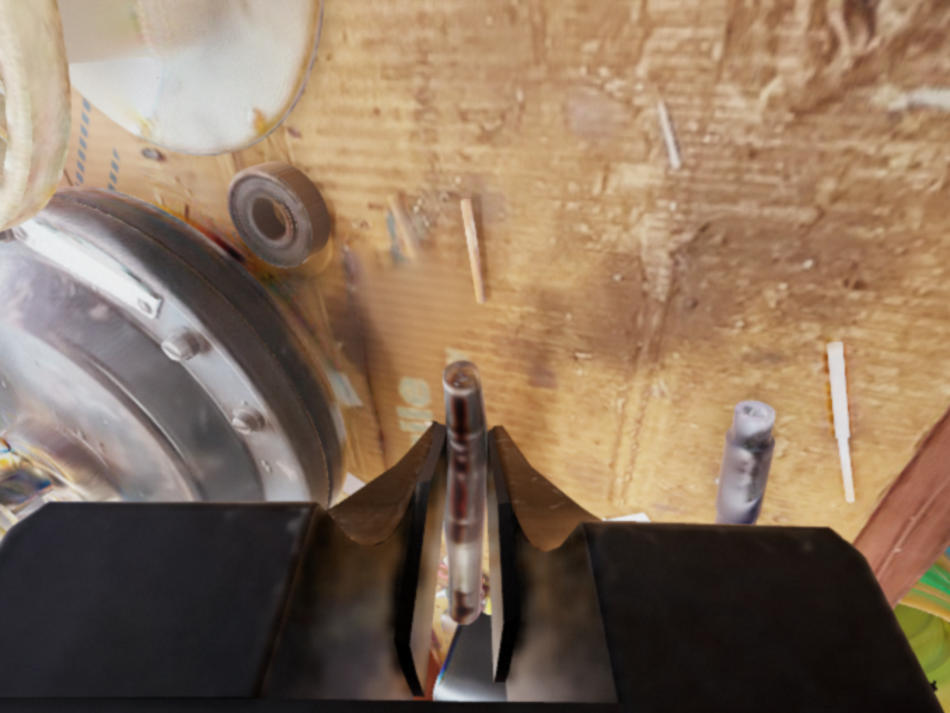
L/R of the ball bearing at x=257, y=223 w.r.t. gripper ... Left
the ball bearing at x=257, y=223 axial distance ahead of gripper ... 0.074 meters
